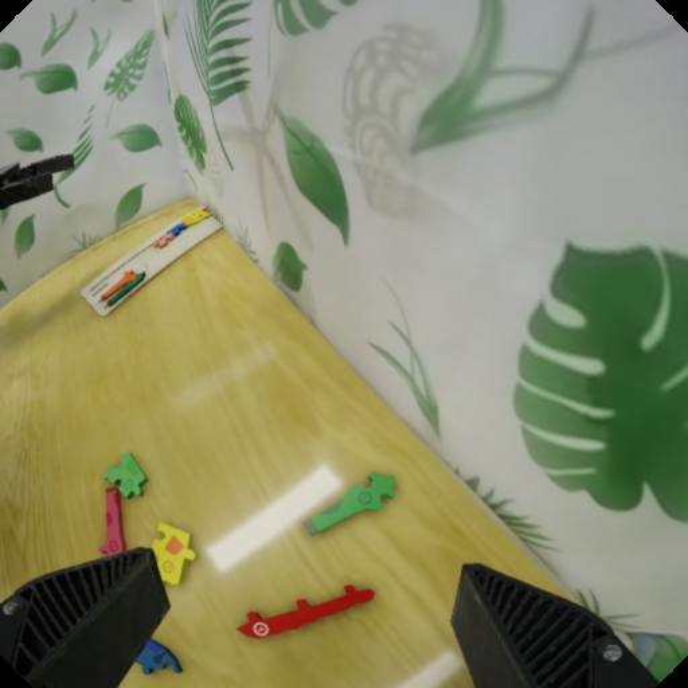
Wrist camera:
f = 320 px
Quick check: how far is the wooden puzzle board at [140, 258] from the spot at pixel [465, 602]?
24.3 inches

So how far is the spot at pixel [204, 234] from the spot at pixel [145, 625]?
22.2 inches

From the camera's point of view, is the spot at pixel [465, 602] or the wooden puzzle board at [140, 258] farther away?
The wooden puzzle board at [140, 258]

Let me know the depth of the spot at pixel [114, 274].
17.9 inches

